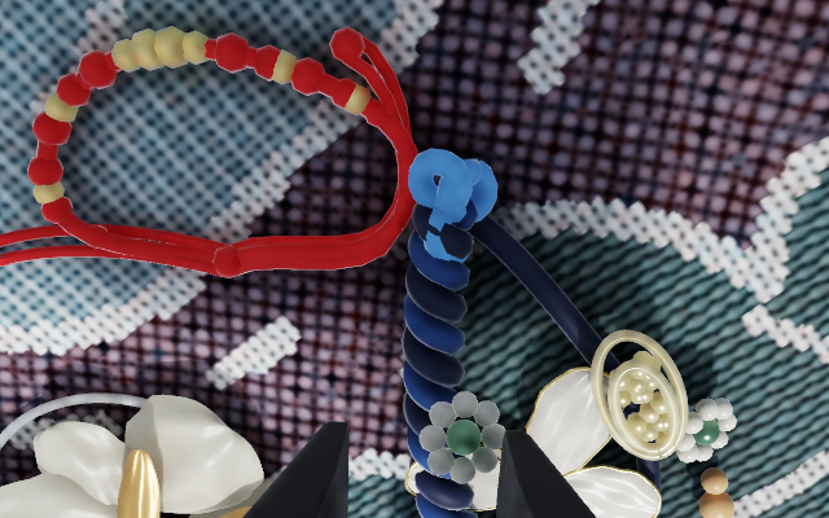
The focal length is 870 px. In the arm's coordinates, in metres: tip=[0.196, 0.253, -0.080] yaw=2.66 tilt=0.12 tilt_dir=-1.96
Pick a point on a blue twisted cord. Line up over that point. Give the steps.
Blue twisted cord: at (426, 303)
Spot straight below the gripper: (426, 400)
Error right in the image ≈ -0.001 m
Error up in the image ≈ 0.017 m
Image right, in the arm's axes = (cos(yaw), sin(yaw)) = (cos(2.66), sin(2.66)) = (-0.886, 0.463)
Image up, in the arm's axes = (-sin(yaw), cos(yaw)) = (-0.463, -0.886)
Move = error right * image right + error up * image up = -0.001 * (-0.886, 0.463) + 0.017 * (-0.463, -0.886) = (-0.007, -0.016) m
Target = tip + move = (0.196, 0.253) + (-0.007, -0.016) = (0.189, 0.237) m
Distance to move = sqrt((-0.007)^2 + (-0.016)^2) = 0.017 m
Lined up already (within 0.02 m)? 0.017 < 0.02, so yes
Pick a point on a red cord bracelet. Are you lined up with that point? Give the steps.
Red cord bracelet: at (123, 240)
Spot straight below the gripper: (426, 400)
Error right in the image ≈ -0.047 m
Error up in the image ≈ 0.022 m
Image right, in the arm's axes = (cos(yaw), sin(yaw)) = (cos(2.66), sin(2.66)) = (-0.886, 0.463)
Image up, in the arm's axes = (-sin(yaw), cos(yaw)) = (-0.463, -0.886)
Move = error right * image right + error up * image up = -0.047 * (-0.886, 0.463) + 0.022 * (-0.463, -0.886) = (0.031, -0.041) m
Target = tip + move = (0.196, 0.253) + (0.031, -0.041) = (0.227, 0.212) m
Distance to move = sqrt(0.031^2 + (-0.041)^2) = 0.051 m
Lined up (within 0.02 m)? 0.051 >= 0.02, so no
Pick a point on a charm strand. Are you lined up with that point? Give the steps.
Charm strand: at (701, 429)
Spot straight below the gripper: (426, 400)
Error right in the image ≈ 0.043 m
Error up in the image ≈ -0.002 m
Image right, in the arm's axes = (cos(yaw), sin(yaw)) = (cos(2.66), sin(2.66)) = (-0.886, 0.463)
Image up, in the arm's axes = (-sin(yaw), cos(yaw)) = (-0.463, -0.886)
Move = error right * image right + error up * image up = 0.043 * (-0.886, 0.463) + (-0.002) * (-0.463, -0.886) = (-0.037, 0.022) m
Target = tip + move = (0.196, 0.253) + (-0.037, 0.022) = (0.159, 0.275) m
Distance to move = sqrt((-0.037)^2 + 0.022^2) = 0.043 m
Lined up (within 0.02 m)? 0.043 >= 0.02, so no
